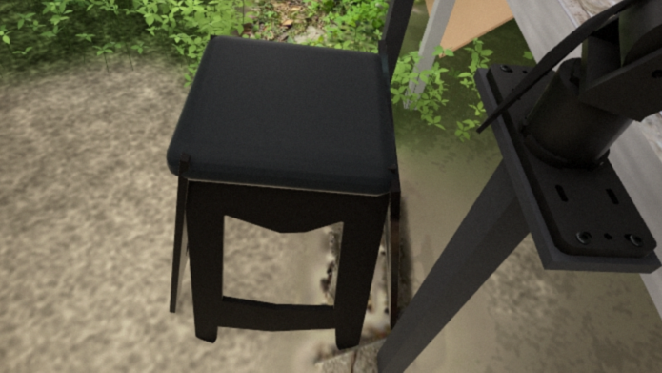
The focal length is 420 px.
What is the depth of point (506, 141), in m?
0.347
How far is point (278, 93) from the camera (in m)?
0.622
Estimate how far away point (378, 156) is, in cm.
56.4
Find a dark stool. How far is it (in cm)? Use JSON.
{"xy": [248, 116], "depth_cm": 58.1}
